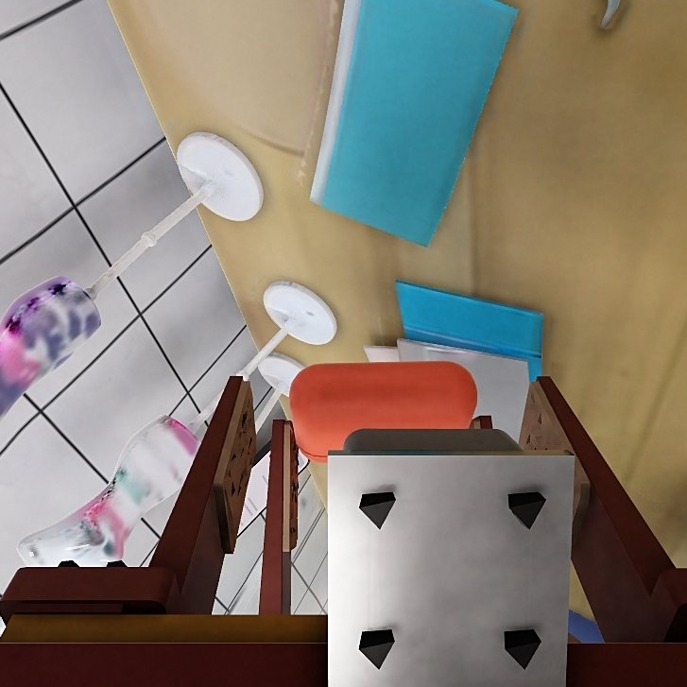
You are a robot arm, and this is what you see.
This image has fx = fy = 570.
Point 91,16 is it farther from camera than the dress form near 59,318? yes
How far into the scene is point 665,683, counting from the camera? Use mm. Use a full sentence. The camera sees point 665,683 at a depth of 74mm.
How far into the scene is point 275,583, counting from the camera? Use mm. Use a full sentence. Point 275,583 is at a depth of 171mm.
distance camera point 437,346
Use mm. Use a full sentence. The distance between the lens and point 437,346 is 381mm.
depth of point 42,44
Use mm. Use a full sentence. From the lens, point 42,44 is about 329mm away.
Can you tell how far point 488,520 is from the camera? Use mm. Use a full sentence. In camera coordinates, point 488,520 has a depth of 63mm.
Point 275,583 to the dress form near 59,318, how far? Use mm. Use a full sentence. The actual distance between point 275,583 and the dress form near 59,318 is close to 174mm.
